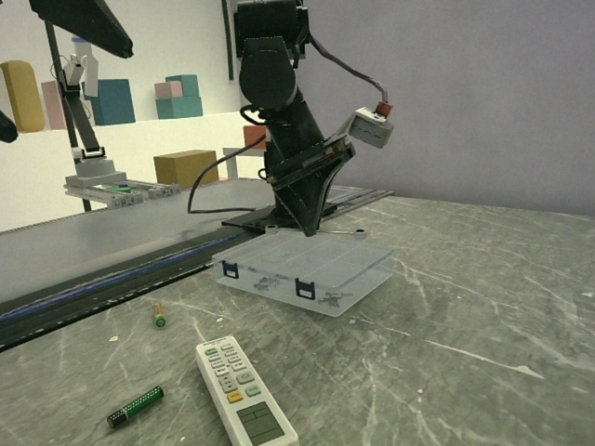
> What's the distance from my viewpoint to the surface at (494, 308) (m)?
0.458 m
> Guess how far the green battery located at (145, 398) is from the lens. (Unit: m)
0.345 m
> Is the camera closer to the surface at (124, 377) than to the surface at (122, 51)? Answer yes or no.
no
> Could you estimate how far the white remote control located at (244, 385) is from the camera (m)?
0.334 m
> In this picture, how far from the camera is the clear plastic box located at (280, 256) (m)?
0.546 m
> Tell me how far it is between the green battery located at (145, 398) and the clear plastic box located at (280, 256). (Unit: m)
0.242 m
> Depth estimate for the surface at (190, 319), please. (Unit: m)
0.486 m
